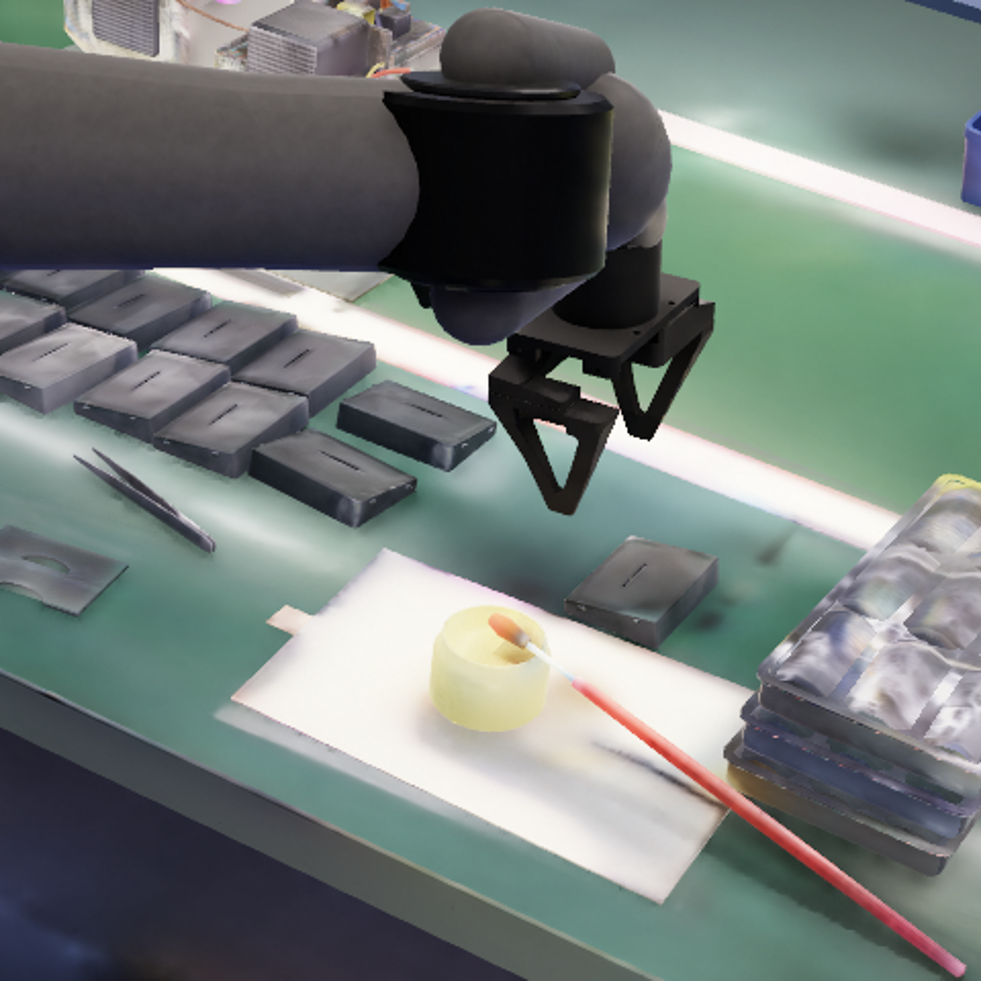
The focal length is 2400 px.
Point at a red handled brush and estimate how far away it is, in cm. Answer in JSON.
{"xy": [796, 849], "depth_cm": 112.2}
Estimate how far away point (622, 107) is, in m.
0.888
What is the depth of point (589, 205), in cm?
83.0
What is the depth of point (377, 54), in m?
1.573
